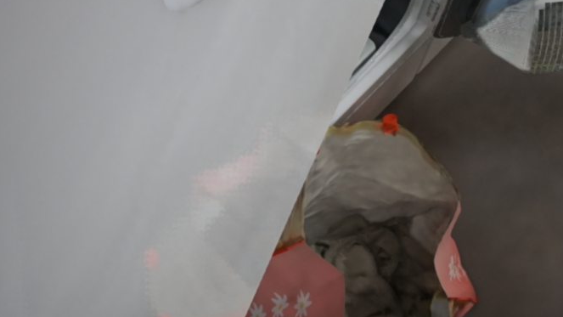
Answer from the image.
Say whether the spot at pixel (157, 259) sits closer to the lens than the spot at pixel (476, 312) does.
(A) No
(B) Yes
B
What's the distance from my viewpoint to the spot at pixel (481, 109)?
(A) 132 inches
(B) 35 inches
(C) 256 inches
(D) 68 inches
D
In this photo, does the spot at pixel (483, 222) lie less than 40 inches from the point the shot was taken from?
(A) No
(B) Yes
A
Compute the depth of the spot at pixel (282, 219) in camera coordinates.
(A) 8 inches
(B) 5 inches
A
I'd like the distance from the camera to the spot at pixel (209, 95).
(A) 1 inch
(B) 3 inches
B
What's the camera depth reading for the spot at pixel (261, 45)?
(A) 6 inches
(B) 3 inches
B
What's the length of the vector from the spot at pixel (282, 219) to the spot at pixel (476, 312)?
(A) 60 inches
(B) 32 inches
A
